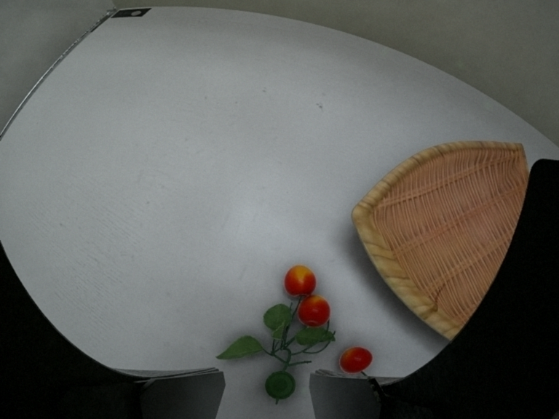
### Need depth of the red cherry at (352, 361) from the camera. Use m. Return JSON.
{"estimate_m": 0.160}

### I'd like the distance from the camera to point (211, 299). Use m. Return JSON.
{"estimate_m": 0.198}

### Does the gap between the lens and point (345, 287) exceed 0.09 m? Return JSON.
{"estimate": true}

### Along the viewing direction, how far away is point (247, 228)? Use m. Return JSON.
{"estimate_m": 0.218}

